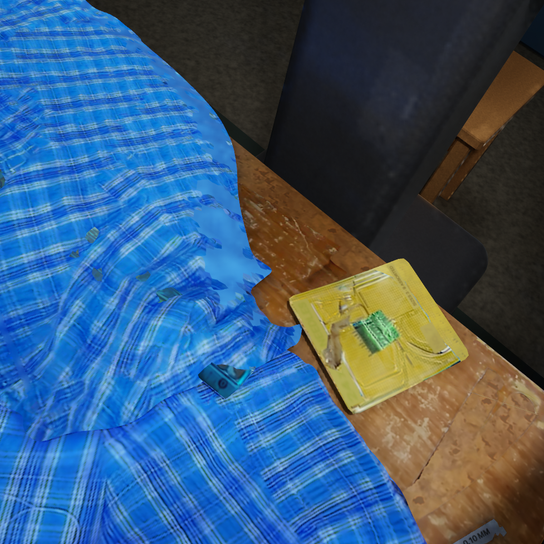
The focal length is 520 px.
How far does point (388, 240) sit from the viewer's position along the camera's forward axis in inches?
37.29

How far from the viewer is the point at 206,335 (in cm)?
35.6

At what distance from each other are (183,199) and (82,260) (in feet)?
0.306

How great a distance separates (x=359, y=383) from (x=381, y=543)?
0.368ft

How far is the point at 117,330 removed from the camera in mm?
350

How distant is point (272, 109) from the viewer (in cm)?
142.1

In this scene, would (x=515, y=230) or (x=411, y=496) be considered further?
(x=515, y=230)

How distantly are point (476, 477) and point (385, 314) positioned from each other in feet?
0.440

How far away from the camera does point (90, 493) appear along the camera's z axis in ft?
1.024

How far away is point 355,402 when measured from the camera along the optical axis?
0.370 meters

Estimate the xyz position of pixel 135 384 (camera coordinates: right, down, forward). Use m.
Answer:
(-0.087, 0.072, 0.332)

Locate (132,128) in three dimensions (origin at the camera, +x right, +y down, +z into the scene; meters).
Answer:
(-0.118, -0.121, 0.443)

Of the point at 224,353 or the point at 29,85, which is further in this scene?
the point at 29,85

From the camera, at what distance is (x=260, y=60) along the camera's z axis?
59.71 inches

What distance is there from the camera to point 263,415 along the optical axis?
0.351 metres

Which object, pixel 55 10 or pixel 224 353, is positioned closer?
pixel 224 353

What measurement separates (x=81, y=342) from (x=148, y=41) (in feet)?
4.395
